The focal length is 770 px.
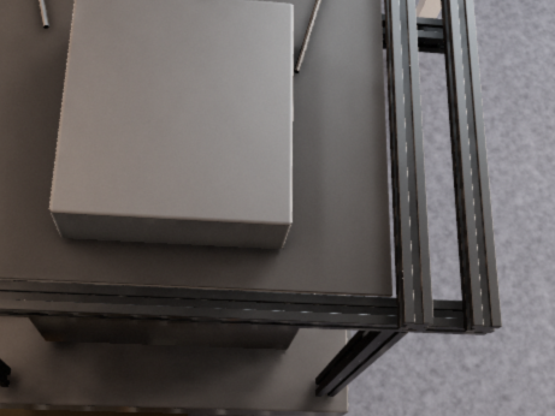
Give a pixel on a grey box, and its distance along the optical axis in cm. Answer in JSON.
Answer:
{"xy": [157, 155], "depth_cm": 75.5}

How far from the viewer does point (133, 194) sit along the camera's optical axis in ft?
2.417

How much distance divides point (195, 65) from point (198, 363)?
0.588 metres

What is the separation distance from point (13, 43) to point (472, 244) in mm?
548

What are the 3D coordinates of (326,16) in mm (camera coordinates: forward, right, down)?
(929, 59, -228)

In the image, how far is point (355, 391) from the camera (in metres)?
1.471

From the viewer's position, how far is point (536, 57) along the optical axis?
183.1cm

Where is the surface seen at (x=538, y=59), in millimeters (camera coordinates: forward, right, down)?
(1830, 617, -349)

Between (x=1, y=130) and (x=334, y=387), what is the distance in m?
0.635

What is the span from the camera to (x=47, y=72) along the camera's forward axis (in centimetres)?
85.6

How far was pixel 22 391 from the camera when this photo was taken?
1.182 metres

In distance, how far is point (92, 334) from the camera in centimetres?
117.1

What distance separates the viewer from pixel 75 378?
47.19 inches

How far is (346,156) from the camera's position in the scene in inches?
33.79

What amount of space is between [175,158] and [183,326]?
42.4 centimetres
